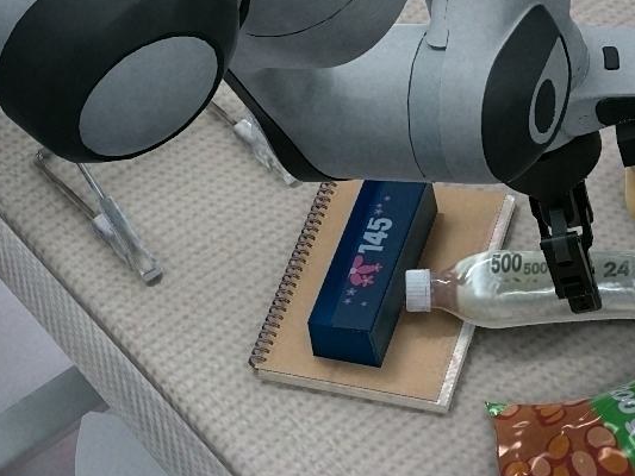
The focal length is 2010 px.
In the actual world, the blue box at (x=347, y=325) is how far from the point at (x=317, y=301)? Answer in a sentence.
The vector from the blue box at (x=347, y=325) to the point at (x=317, y=301) has a length of 0.03 m.
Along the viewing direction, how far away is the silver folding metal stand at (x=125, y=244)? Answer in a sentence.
The silver folding metal stand at (x=125, y=244) appears at a camera distance of 1.56 m.
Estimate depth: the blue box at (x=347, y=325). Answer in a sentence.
The distance from the camera to the blue box at (x=347, y=325) is 1.44 m.
